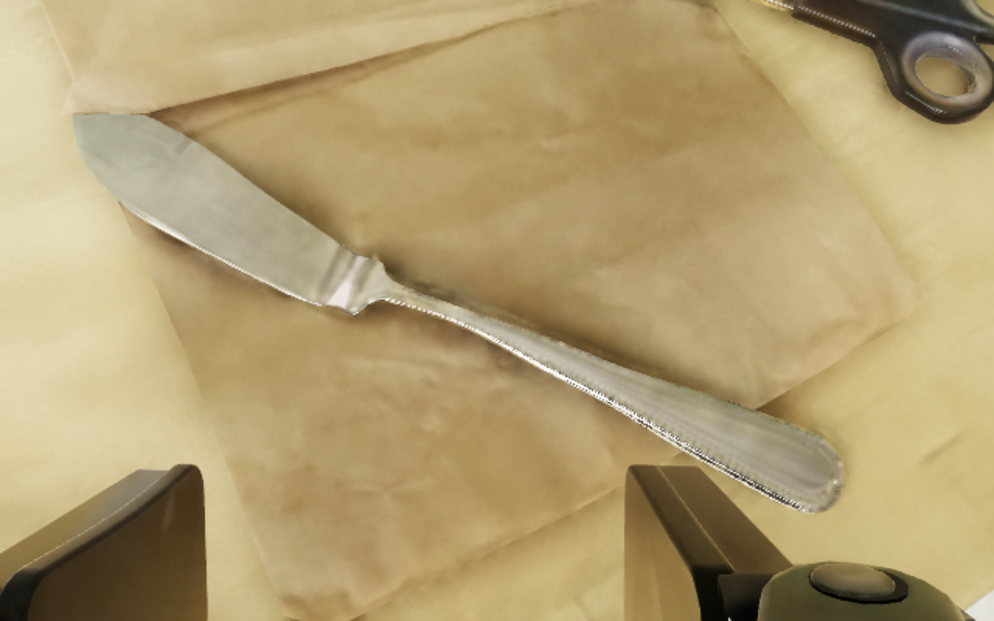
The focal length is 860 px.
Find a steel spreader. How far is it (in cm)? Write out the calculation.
Location: (781, 466)
Endpoints: (74, 137), (838, 500)
Size in the image = √((838 - 74)² + (500 - 137)²) = 846 px
Actual size ≈ 18.9 cm
Depth = focal length · actual size / size in the image = 860 · 18.9 / 846 = 19.2 cm
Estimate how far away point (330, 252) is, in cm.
20.7
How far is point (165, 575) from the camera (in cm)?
8.6
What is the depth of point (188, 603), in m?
0.093
